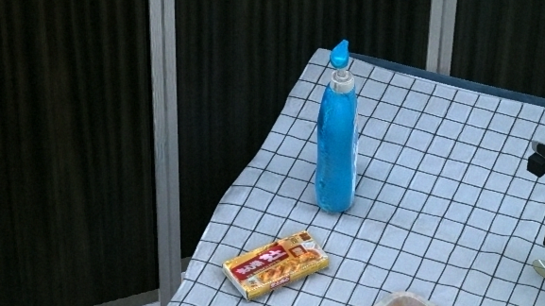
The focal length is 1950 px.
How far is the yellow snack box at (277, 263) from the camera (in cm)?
312.0
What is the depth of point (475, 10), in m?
3.62
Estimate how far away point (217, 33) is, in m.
3.43
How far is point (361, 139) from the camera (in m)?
3.25
